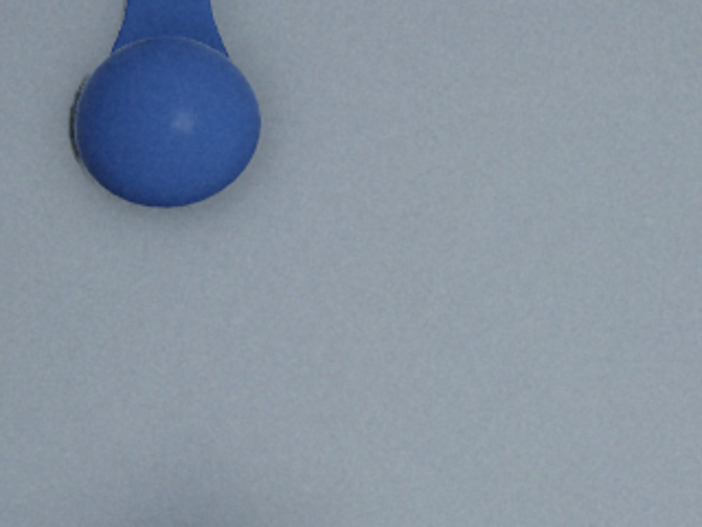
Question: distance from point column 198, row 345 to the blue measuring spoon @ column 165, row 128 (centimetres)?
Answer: 3.8

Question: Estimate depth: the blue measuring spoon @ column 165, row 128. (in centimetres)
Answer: 28.7

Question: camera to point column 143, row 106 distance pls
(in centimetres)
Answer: 28.7

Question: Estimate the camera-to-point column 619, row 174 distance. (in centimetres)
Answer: 29.7

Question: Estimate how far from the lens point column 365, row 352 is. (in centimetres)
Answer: 28.4

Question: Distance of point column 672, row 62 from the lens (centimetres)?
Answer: 30.6

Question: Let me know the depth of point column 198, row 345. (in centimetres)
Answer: 28.6

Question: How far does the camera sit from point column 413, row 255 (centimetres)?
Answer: 29.1

